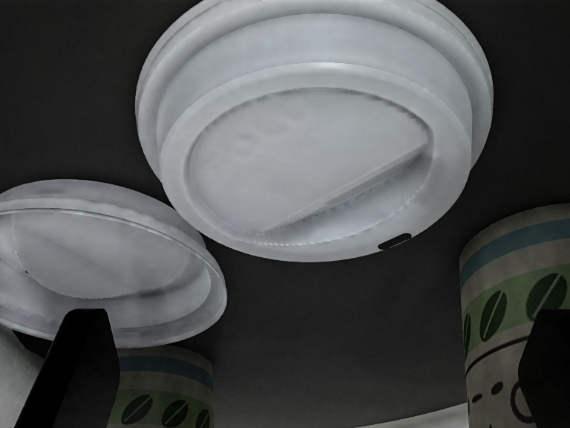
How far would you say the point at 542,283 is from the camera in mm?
159

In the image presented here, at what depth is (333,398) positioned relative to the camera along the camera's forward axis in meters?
0.332

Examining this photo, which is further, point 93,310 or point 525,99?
point 525,99

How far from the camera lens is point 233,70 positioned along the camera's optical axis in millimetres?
112

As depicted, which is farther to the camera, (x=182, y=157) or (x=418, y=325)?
(x=418, y=325)

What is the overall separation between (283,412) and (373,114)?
27.9 cm

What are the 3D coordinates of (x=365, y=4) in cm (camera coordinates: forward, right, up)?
(11.0, 1.6, 4.2)

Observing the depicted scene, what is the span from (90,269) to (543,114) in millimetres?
156

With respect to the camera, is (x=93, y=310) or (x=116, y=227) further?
(x=116, y=227)

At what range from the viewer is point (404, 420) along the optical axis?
1.198 feet

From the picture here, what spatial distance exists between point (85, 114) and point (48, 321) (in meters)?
0.106

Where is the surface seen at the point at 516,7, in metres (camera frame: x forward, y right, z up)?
(0.118, 0.049, 0.044)

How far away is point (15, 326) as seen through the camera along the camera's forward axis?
20.8cm

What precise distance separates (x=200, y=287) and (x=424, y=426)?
8.82 inches

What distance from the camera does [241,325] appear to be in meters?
0.249

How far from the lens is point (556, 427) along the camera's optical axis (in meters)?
0.103

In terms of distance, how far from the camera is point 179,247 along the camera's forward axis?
0.626 feet
